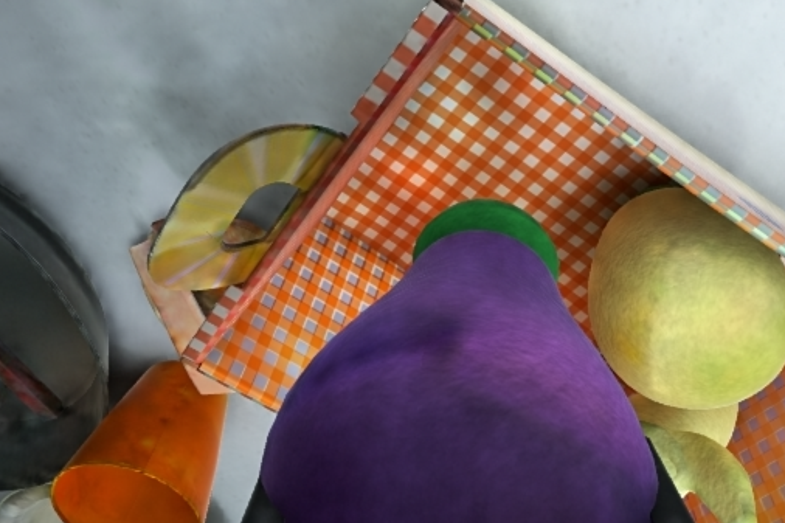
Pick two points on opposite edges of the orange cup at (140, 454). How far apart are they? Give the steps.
True size ≈ 7.2 cm
Opposite edges: (101, 422), (207, 510)
Size in the image = √((207 − 101)² + (510 − 422)²) = 138 px
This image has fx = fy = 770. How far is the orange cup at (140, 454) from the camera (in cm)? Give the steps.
Depth = focal length × true size ÷ size in the image = 770 × 7.2 ÷ 138 = 40.2 cm
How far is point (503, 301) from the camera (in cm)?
14.5
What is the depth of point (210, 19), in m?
0.329
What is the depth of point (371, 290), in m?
0.357
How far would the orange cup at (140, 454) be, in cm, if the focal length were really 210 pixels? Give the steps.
Depth = focal length × true size ÷ size in the image = 210 × 7.2 ÷ 138 = 11.0 cm
